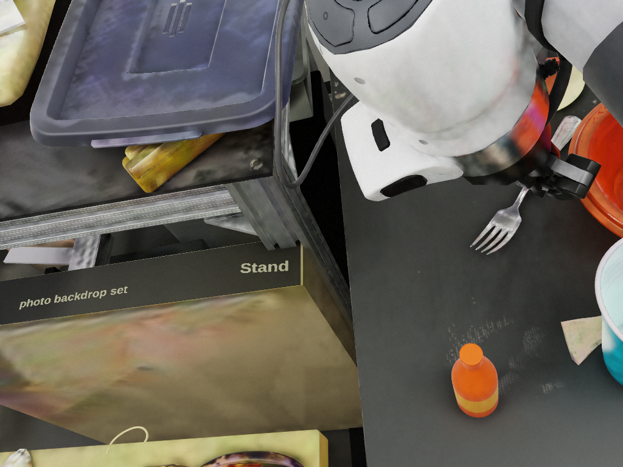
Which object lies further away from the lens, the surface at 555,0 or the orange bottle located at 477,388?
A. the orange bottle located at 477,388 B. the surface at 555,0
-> A
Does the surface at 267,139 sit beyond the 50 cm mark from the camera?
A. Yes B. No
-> A
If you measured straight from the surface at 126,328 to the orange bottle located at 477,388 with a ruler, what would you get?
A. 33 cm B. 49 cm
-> B
